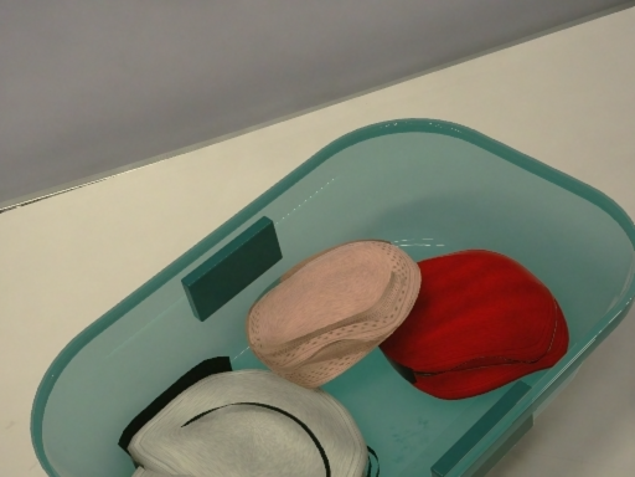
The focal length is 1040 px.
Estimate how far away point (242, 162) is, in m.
0.88
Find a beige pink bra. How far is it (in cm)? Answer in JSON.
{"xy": [293, 324], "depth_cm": 66.6}
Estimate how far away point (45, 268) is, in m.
0.82
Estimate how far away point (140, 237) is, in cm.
83.1
